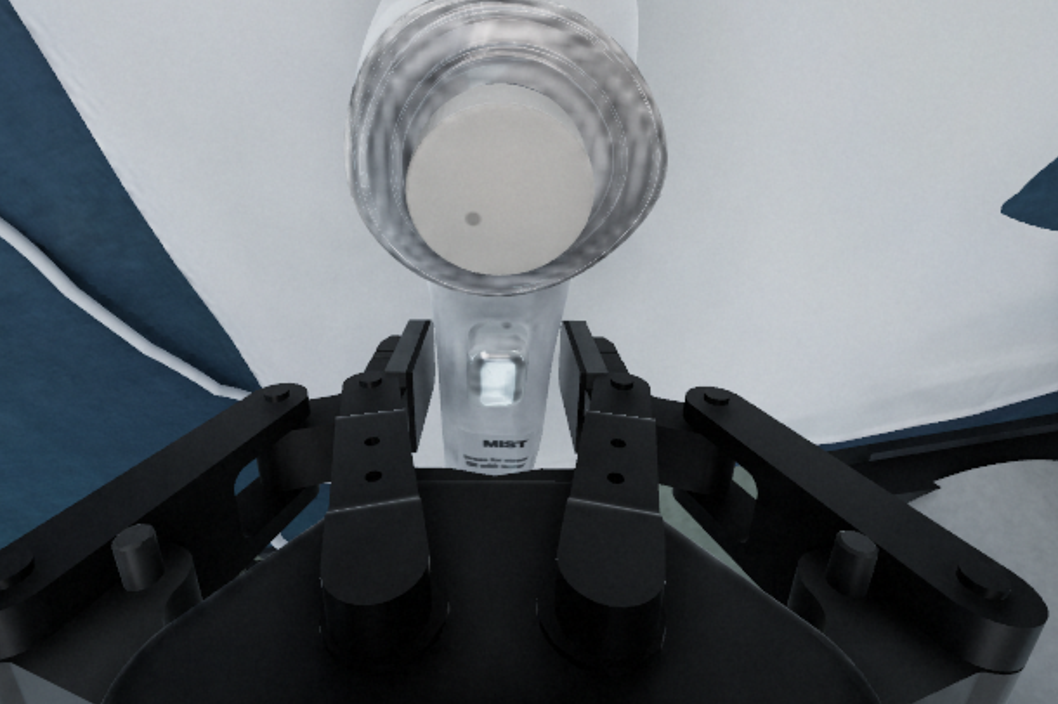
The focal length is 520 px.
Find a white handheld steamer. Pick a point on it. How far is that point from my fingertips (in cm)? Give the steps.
Where the fingertips would meet: pixel (496, 359), depth ≈ 15.4 cm
White handheld steamer: pixel (486, 160), depth ≈ 7.7 cm
Forward = object depth - fingertip depth = 7.7 - 15.4 = -7.7 cm
Right of the fingertips ≈ -0.2 cm
Down from the fingertips ≈ -3.7 cm
Straight-line distance = √(forward² + right² + down²) = √((-7.7)² + (-0.2)² + (-3.7)²) = 8.5 cm
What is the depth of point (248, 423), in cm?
9.8
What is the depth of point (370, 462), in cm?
8.0
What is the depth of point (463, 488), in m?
0.083
